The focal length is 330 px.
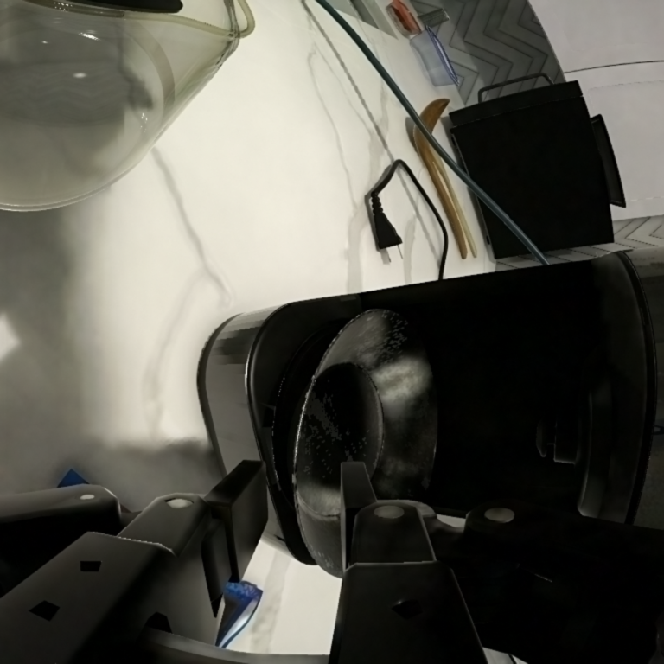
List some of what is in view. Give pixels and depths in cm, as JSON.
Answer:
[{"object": "black box shaped appliance", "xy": [517, 169], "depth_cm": 57.9}, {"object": "brown wooden spoon", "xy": [422, 145], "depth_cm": 41.4}, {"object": "black power cord", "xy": [390, 234], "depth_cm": 29.1}, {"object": "light wooden spatula", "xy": [438, 162], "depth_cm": 49.7}]

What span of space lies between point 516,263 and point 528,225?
16.9cm

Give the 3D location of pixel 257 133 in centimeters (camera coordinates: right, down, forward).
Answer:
(-5.2, -13.7, 19.4)

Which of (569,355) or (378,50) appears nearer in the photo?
(569,355)

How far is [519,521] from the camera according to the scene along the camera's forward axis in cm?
4.0

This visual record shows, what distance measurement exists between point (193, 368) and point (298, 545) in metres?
0.101

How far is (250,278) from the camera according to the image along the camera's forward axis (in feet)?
0.608

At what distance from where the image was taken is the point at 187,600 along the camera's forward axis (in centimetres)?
3.1

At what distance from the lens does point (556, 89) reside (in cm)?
41.8

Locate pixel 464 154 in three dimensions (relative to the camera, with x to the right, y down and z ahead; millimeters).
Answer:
(297, -397, 617)

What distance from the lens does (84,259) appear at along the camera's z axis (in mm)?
112

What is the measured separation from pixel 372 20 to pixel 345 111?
553 mm

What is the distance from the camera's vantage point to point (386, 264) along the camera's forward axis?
0.314 meters

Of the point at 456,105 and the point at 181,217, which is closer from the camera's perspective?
the point at 181,217

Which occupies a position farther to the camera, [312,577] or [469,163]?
[469,163]

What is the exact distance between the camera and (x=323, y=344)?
16.5 cm

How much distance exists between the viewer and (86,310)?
0.112 metres

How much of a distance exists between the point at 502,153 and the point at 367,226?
524 millimetres
